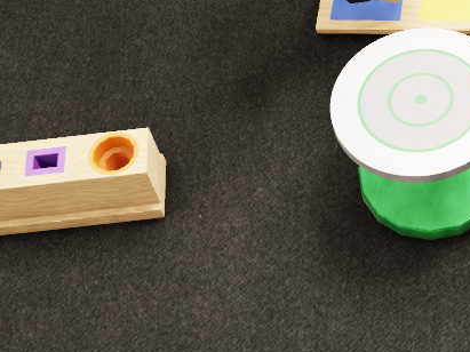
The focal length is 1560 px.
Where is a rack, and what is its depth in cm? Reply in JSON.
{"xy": [30, 176], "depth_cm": 107.4}
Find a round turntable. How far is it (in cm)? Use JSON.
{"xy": [430, 167], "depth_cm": 99.1}
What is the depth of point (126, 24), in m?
1.211
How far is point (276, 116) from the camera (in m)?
1.145
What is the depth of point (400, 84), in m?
1.030
